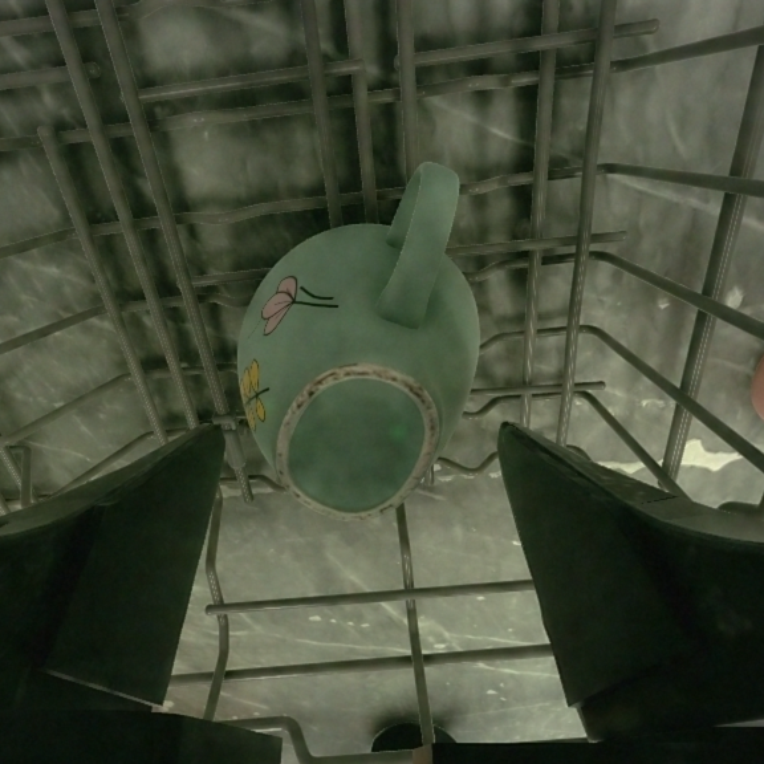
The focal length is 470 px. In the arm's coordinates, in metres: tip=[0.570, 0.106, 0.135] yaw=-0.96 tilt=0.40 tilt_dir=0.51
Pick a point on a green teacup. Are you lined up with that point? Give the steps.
Green teacup: pixel (370, 315)
Where the gripper would land: (354, 359)
Error right in the picture ≈ 0.004 m
Error up in the picture ≈ 0.036 m
Picture right, in the arm's axes = (cos(yaw), sin(yaw)) = (cos(-0.96), sin(-0.96)) = (0.574, -0.819)
Picture up, in the arm's axes = (-sin(yaw), cos(yaw)) = (0.819, 0.574)
Move = error right × picture right + error up × picture up = 0.004 × (0.574, -0.819) + 0.036 × (0.819, 0.574) = (0.032, 0.017) m
Target = tip + move = (0.570, 0.106) + (0.032, 0.017) = (0.602, 0.123) m
Distance to move = √(0.032² + 0.017²) = 0.036 m
Lined up (within 0.02 m)? 0.036 ≥ 0.02, so no
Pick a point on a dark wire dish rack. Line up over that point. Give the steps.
Dark wire dish rack: pixel (750, 139)
Where the gripper would land: (354, 359)
Error right in the picture ≈ 0.090 m
Error up in the picture ≈ 0.073 m
Picture right, in the arm's axes = (cos(yaw), sin(yaw)) = (cos(-0.96), sin(-0.96)) = (0.574, -0.819)
Picture up, in the arm's axes = (-sin(yaw), cos(yaw)) = (0.819, 0.574)
Move = error right × picture right + error up × picture up = 0.090 × (0.574, -0.819) + 0.073 × (0.819, 0.574) = (0.111, -0.032) m
Target = tip + move = (0.570, 0.106) + (0.111, -0.032) = (0.681, 0.074) m
Distance to move = √(0.111² + (-0.032)²) = 0.116 m
Lined up before moving (within 0.02 m)? 0.116 ≥ 0.02, so no
